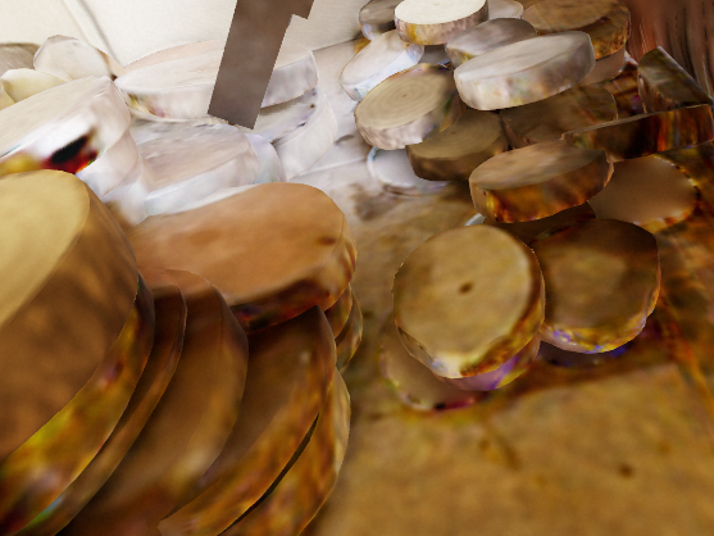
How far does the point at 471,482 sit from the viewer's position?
123 millimetres

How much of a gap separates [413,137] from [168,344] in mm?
118

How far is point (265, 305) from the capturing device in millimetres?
127

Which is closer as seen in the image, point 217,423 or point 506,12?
point 217,423

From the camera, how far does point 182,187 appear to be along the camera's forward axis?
0.541 feet

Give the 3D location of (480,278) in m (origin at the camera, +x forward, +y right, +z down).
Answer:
(0.132, 0.028, 0.002)

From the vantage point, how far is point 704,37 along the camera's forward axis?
158mm

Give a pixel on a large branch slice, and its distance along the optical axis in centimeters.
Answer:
(42, 426), 9.1 centimeters

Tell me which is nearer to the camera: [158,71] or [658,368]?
[658,368]

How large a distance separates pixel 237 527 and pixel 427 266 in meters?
0.066

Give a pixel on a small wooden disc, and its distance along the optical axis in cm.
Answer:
(473, 281), 13.2 cm

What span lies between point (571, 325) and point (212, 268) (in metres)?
0.080

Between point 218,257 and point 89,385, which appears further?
point 218,257

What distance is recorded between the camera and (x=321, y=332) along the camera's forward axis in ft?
0.411

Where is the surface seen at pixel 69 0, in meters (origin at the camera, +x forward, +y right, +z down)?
(0.295, -0.142, -0.133)

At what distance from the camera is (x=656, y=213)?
15.8 centimetres

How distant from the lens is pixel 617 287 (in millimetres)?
128

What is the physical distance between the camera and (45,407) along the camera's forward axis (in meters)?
0.089
